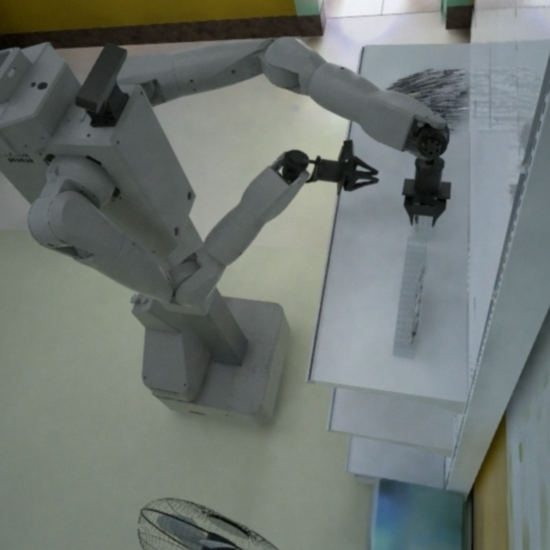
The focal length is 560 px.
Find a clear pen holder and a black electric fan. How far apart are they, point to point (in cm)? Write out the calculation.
Clear pen holder: pixel (405, 350), depth ≈ 128.2 cm
Black electric fan: pixel (174, 524), depth ≈ 135.7 cm
Gap in the image plane ≈ 68.9 cm
Depth gap = 135.7 - 128.2 = 7.5 cm
Straight-line distance = √(gap in the image plane² + depth gap²) = √(68.9² + 7.5²) = 69.3 cm
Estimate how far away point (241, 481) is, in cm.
233.6
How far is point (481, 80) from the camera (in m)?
1.314
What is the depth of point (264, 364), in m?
2.347
